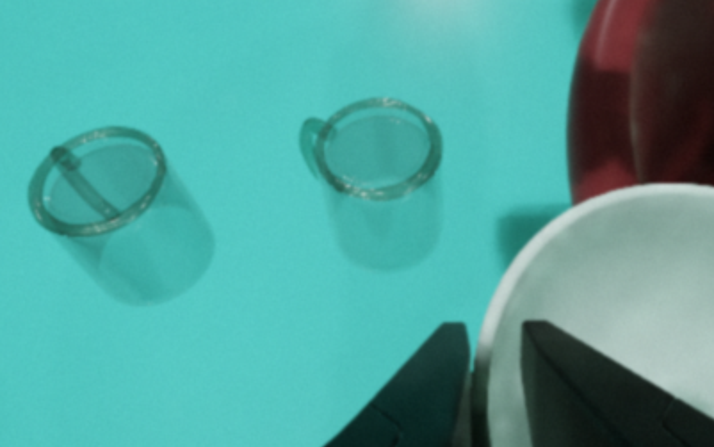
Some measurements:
the clear glass at x=399, y=186 depth (from camera) (cm): 28.4
point x=47, y=243 → the clear glass at x=399, y=186 length (cm): 21.6
Euclidean distance point x=506, y=358 to point x=695, y=230 (cm): 4.3
distance camera to point x=647, y=187 (cm): 10.5
farther from lens, point x=380, y=330 or point x=506, y=358: point x=380, y=330
which nearer point x=47, y=243 vs point x=433, y=314: point x=433, y=314
point x=497, y=389 camera range (cm): 11.9
